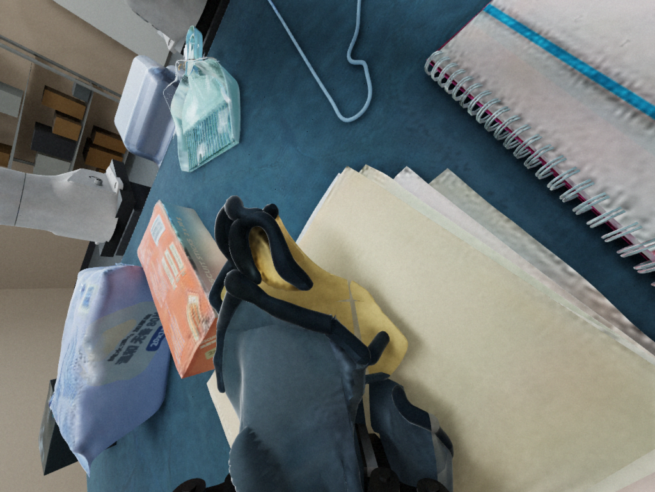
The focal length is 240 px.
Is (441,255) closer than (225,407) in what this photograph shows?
Yes

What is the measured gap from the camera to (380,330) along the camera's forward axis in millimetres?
140

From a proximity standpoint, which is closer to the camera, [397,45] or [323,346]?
[323,346]

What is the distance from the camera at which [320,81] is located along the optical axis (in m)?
0.242

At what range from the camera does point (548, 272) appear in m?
0.127

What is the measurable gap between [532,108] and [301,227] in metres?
0.185

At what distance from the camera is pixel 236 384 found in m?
0.141

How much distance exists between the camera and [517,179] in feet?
0.463

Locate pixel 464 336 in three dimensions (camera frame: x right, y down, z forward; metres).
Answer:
(0.079, 0.052, 0.135)

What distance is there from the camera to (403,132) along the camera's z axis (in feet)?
0.613

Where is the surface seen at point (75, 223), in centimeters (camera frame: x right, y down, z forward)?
(-54.5, -4.9, 51.0)

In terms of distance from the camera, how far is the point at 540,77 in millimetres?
131

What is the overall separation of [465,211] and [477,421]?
0.395 ft

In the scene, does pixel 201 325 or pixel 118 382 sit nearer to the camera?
pixel 201 325

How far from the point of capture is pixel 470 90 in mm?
148

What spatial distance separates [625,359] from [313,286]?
5.81 inches

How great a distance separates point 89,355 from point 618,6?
52.3cm
